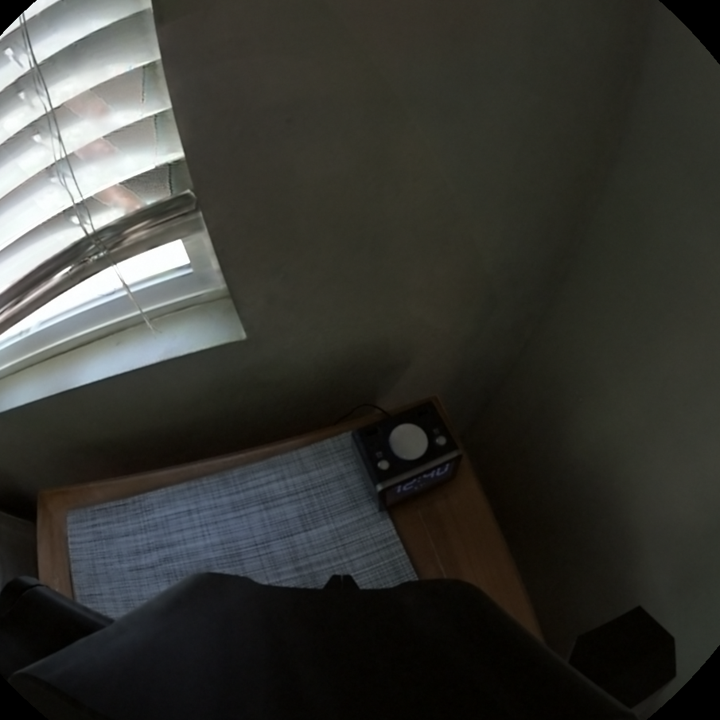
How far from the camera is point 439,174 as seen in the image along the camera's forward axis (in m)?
0.25

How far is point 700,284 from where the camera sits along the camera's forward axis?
21.1cm

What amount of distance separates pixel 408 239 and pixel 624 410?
15.62 inches

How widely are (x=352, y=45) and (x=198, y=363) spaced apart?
0.34m

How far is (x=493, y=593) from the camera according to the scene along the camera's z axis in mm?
276

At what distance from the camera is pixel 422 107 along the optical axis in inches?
7.63

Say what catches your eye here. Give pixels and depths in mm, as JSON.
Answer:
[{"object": "black alarm clock", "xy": [403, 449], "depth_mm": 313}]

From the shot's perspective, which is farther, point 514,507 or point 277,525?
point 514,507

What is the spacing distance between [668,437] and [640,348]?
12.9 centimetres

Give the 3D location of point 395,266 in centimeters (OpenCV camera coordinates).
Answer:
(3.6, -9.6, 32.4)

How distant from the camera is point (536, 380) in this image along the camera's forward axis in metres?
0.56

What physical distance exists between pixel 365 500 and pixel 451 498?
100mm

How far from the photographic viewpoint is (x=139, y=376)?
0.32m

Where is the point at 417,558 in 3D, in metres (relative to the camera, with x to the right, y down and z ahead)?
(0.064, 0.217, 0.307)

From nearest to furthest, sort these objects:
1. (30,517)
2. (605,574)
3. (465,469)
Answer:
(465,469)
(605,574)
(30,517)

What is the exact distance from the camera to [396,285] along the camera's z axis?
347 millimetres

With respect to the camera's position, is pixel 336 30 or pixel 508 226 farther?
pixel 508 226

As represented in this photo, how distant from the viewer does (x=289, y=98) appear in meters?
0.17
